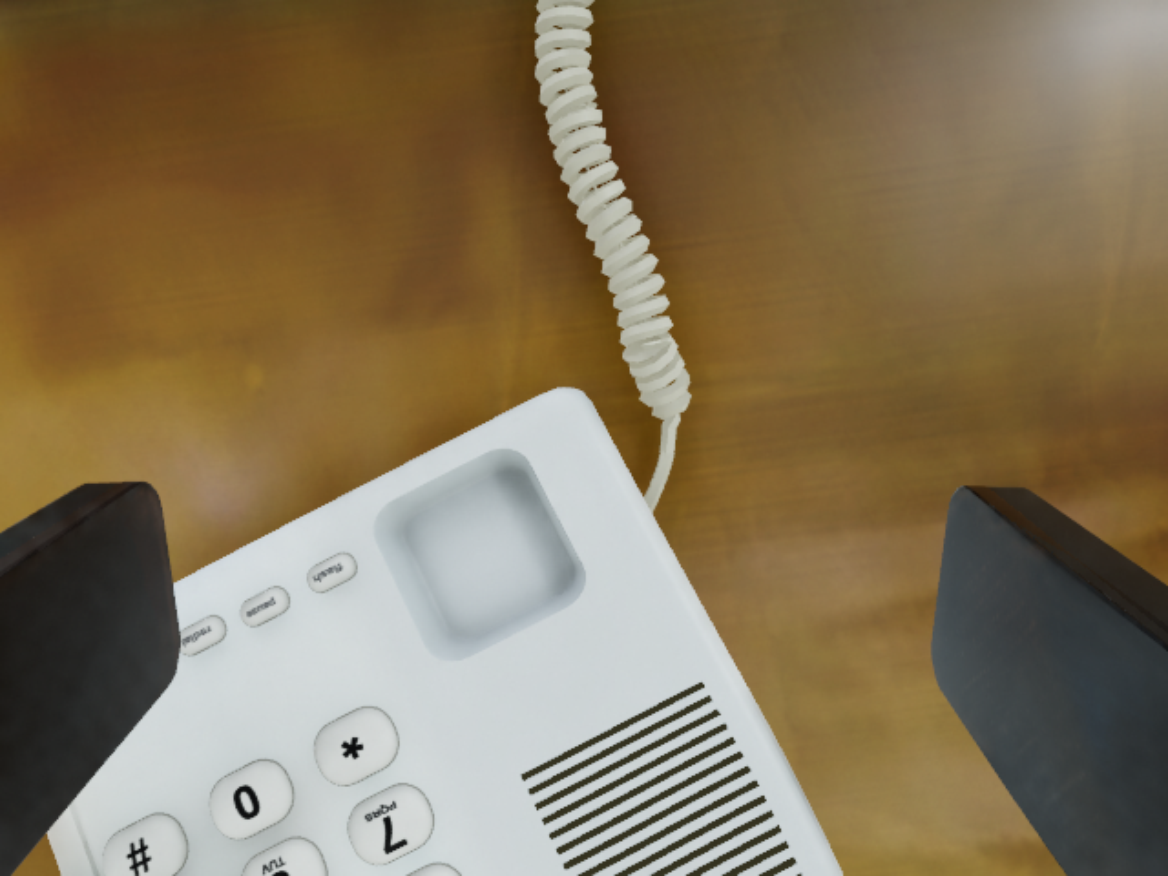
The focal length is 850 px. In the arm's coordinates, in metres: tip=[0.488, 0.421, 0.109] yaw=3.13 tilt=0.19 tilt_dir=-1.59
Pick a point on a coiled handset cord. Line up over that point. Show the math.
Coiled handset cord: at (625, 265)
Spot straight below the gripper: (570, 439)
Offset right in the picture ≈ 0.013 m
Offset up in the picture ≈ 0.041 m
Picture right, in the arm's axes = (cos(yaw), sin(yaw)) = (cos(3.13), sin(3.13)) = (-1.000, 0.012)
Picture up, in the arm's axes = (-sin(yaw), cos(yaw)) = (-0.012, -1.000)
Move = offset right × picture right + offset up × picture up = 0.013 × (-1.000, 0.012) + 0.041 × (-0.012, -1.000) = (-0.013, -0.041) m
Goal = tip + move = (0.488, 0.421) + (-0.013, -0.041) = (0.475, 0.380) m
Length of the move = √((-0.013)² + (-0.041)²) = 0.043 m
Lined up before the move (within 0.02 m)? 0.043 ≥ 0.02, so no
